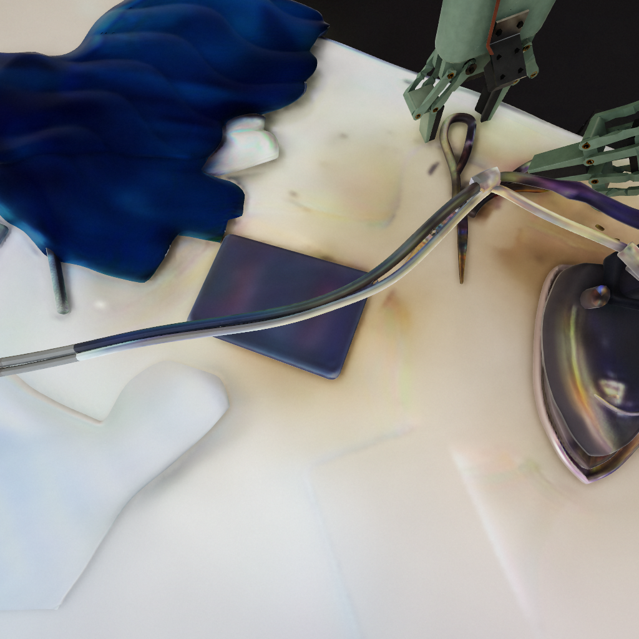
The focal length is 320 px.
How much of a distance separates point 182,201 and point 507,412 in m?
0.461

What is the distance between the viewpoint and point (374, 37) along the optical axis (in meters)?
1.501

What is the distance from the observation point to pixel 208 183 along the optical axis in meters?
0.424

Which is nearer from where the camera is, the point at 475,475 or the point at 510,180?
the point at 510,180

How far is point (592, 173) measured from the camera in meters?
0.318

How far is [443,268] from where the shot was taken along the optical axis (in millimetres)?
367

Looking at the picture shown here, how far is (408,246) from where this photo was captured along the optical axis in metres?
0.222

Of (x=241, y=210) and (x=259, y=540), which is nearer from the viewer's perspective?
(x=259, y=540)

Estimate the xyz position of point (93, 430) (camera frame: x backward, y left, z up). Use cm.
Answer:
(-37.4, 26.5, -13.0)

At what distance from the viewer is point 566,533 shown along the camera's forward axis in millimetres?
294

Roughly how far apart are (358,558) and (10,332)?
519 mm

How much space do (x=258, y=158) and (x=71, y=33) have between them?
1.562 ft

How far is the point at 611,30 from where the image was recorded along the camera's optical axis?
1.329 m

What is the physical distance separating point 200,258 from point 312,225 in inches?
5.97

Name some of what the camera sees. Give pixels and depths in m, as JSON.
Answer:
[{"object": "scissors", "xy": [464, 157], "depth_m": 0.383}, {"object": "long thin cable", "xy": [162, 334], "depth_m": 0.232}, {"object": "dark grey rod", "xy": [54, 268], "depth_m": 0.433}, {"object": "black steam iron", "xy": [600, 401], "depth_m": 0.273}, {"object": "small white crumpled cloth", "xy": [251, 150], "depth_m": 0.419}]

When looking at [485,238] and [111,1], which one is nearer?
[485,238]

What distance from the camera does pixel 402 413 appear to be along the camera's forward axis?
13.30 inches

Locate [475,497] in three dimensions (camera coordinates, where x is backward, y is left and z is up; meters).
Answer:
(-0.311, -0.152, -0.173)
